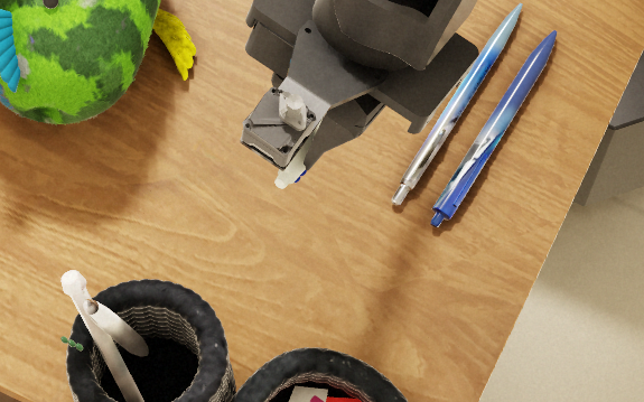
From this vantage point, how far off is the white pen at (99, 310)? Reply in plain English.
The white pen at (99, 310) appears at a camera distance of 1.23 m.
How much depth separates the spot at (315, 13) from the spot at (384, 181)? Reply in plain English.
The front-to-back separation from the spot at (315, 13) back to the spot at (384, 181) is 0.23 m.
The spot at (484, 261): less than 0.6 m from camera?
no
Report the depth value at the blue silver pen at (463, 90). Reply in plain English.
The depth of the blue silver pen at (463, 90) is 1.40 m.
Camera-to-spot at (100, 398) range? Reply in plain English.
In this image, the depth of the spot at (100, 398) is roughly 1.26 m.
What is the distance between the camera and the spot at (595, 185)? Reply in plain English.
Looking through the camera, the spot at (595, 185) is about 2.14 m away.
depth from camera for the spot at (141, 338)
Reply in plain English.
The spot at (141, 338) sits 1.31 m from the camera.
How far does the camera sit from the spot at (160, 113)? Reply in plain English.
The spot at (160, 113) appears at a camera distance of 1.40 m.
